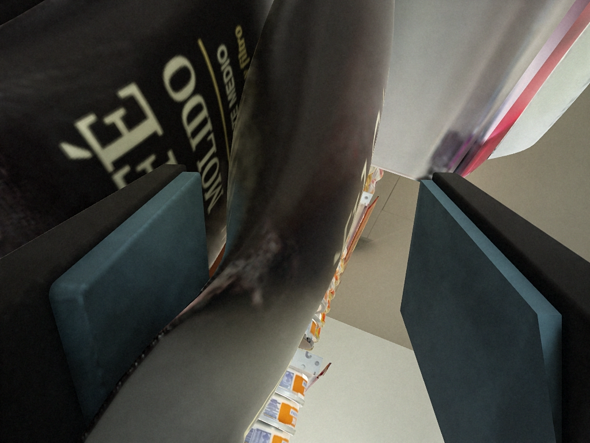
nearer of pixel (551, 130) and pixel (63, 304) ... pixel (63, 304)
estimated depth of the black coffee bag seen at (305, 112) ... 4.3 centimeters
pixel (577, 27) depth ... 9.9 centimeters
nearest to cam (pixel (573, 143)|pixel (96, 143)) ... pixel (96, 143)
pixel (63, 304) to pixel (551, 130) straight line ... 185.2 centimeters
estimated depth of pixel (412, 292) ... 6.9 centimeters
